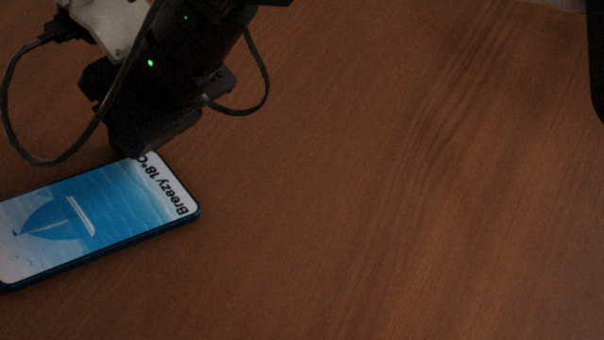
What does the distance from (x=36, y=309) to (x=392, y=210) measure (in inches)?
10.99

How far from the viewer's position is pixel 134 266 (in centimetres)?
79.5

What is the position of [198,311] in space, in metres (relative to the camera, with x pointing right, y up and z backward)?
(-0.071, -0.096, -0.775)

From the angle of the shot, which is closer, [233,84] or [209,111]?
[233,84]

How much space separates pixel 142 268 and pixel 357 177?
19.5cm

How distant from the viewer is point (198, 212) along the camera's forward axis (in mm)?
831

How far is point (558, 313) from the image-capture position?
0.820 metres

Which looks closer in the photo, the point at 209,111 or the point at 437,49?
the point at 209,111

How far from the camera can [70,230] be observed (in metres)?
0.800

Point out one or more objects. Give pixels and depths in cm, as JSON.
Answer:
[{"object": "blue phone", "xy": [128, 202], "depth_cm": 82.7}]

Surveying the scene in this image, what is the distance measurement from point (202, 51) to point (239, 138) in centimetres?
18.9

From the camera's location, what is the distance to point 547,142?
3.141 ft

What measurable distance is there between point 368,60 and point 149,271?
0.315 m

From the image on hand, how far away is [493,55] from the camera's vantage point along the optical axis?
1036 mm

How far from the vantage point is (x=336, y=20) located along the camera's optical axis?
40.97 inches

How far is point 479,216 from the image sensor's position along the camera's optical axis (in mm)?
881

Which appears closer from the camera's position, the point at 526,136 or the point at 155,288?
the point at 155,288

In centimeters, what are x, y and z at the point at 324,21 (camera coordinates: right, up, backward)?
(2.0, 13.6, -103.7)
